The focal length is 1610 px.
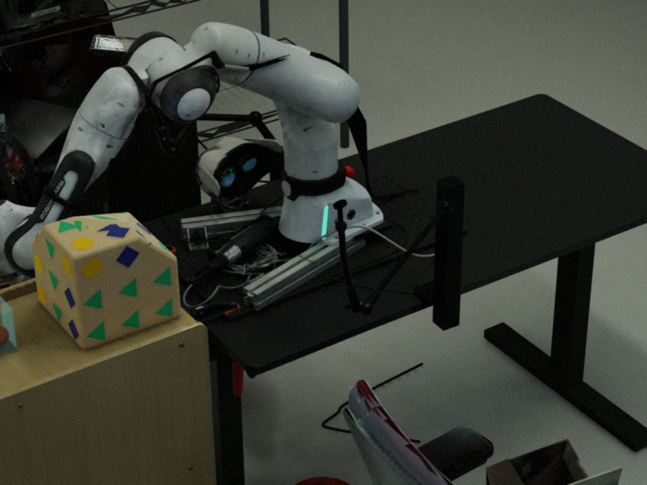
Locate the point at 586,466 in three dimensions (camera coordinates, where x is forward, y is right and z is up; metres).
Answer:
(3.897, 0.636, -0.541)

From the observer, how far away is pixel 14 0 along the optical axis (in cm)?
442.7

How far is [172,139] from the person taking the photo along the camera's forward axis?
351.8cm

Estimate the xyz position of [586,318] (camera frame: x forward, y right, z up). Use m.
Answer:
(4.021, 0.655, -0.190)

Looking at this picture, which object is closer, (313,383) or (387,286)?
(387,286)

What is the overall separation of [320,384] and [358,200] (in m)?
0.953

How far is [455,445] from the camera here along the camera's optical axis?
2751 millimetres

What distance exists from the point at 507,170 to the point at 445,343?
78.2 cm

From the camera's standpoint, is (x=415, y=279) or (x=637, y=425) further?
(x=637, y=425)

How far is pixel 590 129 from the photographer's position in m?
3.873

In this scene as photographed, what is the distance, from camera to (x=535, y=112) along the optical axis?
3950 millimetres

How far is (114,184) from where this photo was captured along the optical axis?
15.231 feet

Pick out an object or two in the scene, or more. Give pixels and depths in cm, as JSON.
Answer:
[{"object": "colored toy block", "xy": [116, 270], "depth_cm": 253.9}, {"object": "headset", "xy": [237, 174], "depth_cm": 348.0}, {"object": "grey cable", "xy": [256, 261], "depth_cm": 334.1}]

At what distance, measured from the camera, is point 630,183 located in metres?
3.645

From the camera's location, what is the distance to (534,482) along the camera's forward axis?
10.260ft

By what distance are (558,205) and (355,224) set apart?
48.9cm

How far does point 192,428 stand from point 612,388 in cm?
175.6
